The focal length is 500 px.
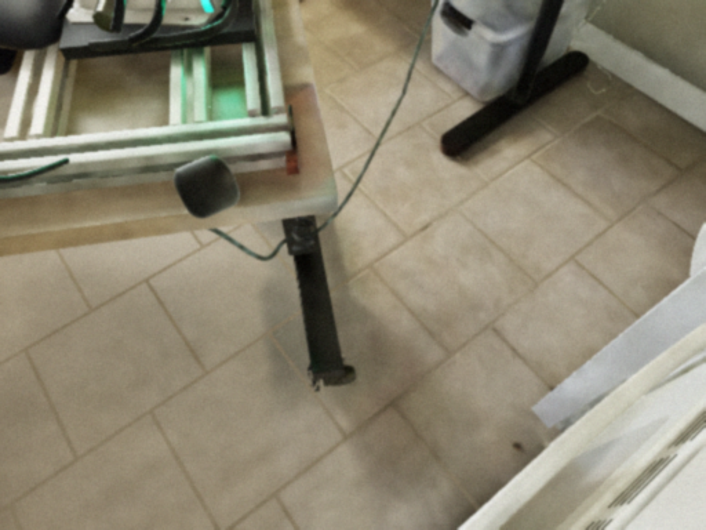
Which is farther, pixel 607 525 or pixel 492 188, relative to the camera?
pixel 492 188

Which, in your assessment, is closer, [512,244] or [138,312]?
[138,312]

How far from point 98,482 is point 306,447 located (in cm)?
42.9

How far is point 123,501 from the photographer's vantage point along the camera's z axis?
3.323ft

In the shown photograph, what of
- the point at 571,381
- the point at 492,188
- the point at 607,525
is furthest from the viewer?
the point at 492,188

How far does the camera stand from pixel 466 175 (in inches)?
57.15

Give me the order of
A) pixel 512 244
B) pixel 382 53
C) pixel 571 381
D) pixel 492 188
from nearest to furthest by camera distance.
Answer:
pixel 571 381, pixel 512 244, pixel 492 188, pixel 382 53

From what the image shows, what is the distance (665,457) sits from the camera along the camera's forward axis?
1.097 feet

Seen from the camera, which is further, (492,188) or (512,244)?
(492,188)

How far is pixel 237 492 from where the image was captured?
1024mm

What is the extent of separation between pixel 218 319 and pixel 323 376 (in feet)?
1.189

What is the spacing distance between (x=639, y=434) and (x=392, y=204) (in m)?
0.992

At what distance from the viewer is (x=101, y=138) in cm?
48.2

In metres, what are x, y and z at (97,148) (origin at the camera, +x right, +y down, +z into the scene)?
(-0.248, -0.113, 0.488)

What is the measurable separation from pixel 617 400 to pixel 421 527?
789 mm

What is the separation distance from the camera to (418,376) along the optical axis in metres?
1.150

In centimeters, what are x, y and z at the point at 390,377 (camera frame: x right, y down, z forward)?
(8.7, 25.7, 114.8)

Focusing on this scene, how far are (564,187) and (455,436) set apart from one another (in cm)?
78.8

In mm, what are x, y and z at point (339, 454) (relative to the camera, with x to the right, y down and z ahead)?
(-28, 401, 1062)

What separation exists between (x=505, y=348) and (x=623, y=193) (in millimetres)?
618

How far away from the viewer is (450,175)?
1.451m

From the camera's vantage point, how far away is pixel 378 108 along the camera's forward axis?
5.211 feet

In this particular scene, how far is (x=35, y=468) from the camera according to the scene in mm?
1043
